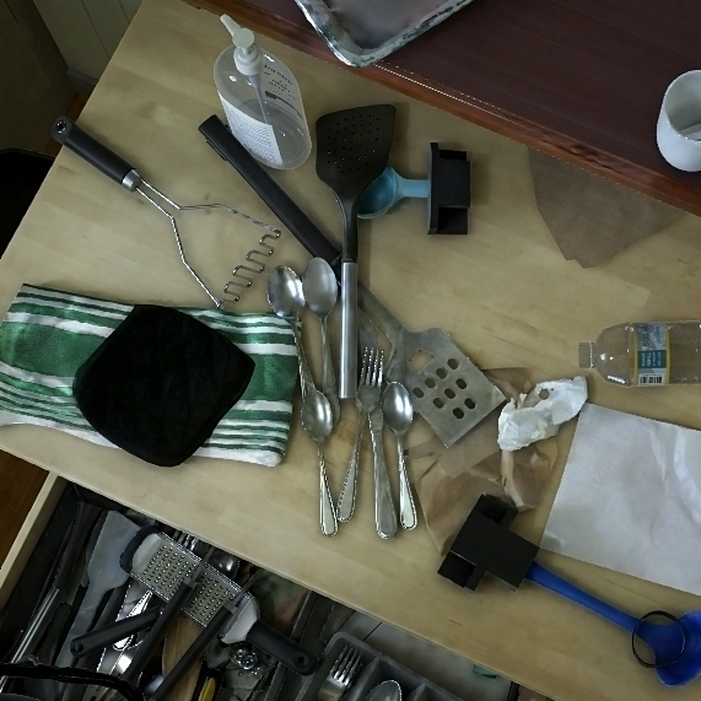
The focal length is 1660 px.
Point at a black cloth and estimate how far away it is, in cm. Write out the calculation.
Location: (168, 414)
Endpoints: (112, 443), (206, 325)
Size in the image = √((206 − 112)² + (443 − 325)²) = 151 px
Real size ≈ 16.7 cm
Distance = focal length × real size / size in the image = 1660 × 16.7 / 151 = 183.6 cm
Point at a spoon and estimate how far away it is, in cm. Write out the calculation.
Location: (402, 421)
Endpoints: (396, 381), (401, 526)
Size in the image = √((401 − 396)² + (526 − 381)²) = 145 px
Real size ≈ 16.2 cm
Distance = focal length × real size / size in the image = 1660 × 16.2 / 145 = 185.5 cm
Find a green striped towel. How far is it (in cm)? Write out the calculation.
Location: (39, 330)
Endpoints: (56, 429), (69, 292)
Size in the image = √((69 − 56)² + (429 − 292)²) = 138 px
Real size ≈ 15.6 cm
Distance = focal length × real size / size in the image = 1660 × 15.6 / 138 = 187.7 cm
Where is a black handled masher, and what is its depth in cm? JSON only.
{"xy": [102, 163], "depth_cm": 191.6}
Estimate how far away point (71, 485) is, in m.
1.987
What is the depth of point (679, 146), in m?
1.700
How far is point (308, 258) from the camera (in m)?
1.915
